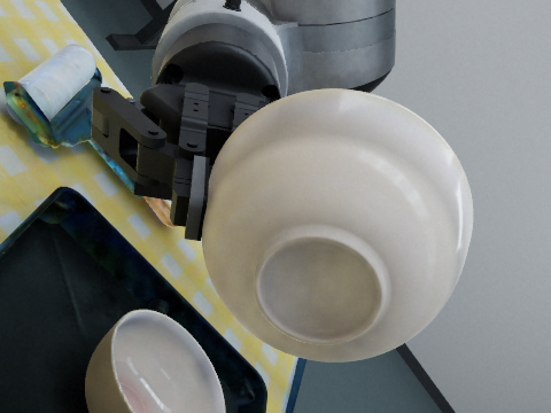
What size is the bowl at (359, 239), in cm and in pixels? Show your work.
Real span ≈ 10.6 cm
Edges: (318, 361), (356, 90)
Span in the image = √((356 - 318)² + (361 - 90)²) = 274 px
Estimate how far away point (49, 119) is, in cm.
53.5
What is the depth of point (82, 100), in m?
0.599
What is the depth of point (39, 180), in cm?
52.1
